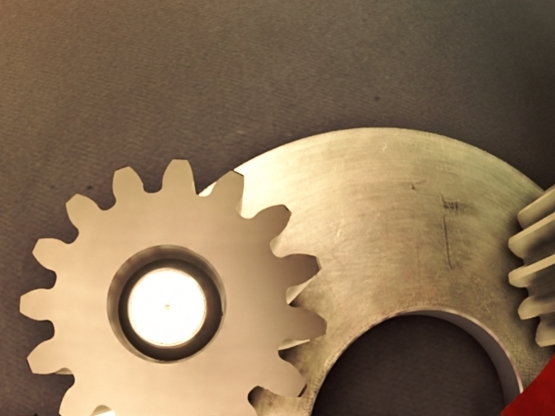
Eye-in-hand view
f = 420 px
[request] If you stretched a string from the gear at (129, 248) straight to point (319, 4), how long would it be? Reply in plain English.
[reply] Measured in 3D, the distance from the gear at (129, 248) to point (319, 4) is 105 mm.
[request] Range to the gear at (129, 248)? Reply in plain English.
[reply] Seen from the camera, the gear at (129, 248) lies at a depth of 54 mm.
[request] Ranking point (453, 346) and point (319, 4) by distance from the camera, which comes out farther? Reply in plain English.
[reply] For point (453, 346) versus point (319, 4), the deeper object is point (319, 4).
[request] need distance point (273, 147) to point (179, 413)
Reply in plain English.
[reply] The distance separating point (273, 147) and point (179, 413) is roughly 69 mm.
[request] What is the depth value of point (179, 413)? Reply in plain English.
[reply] Looking through the camera, point (179, 413) is about 47 mm away.
